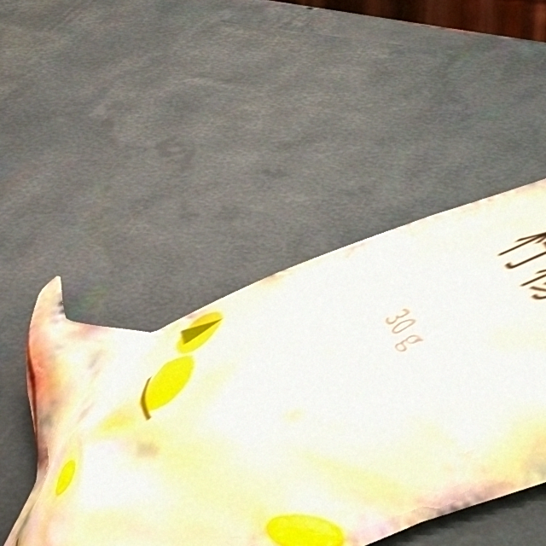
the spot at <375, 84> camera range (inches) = 23
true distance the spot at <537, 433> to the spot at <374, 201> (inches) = 6
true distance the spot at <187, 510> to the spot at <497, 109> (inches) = 10
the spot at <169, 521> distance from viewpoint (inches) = 14
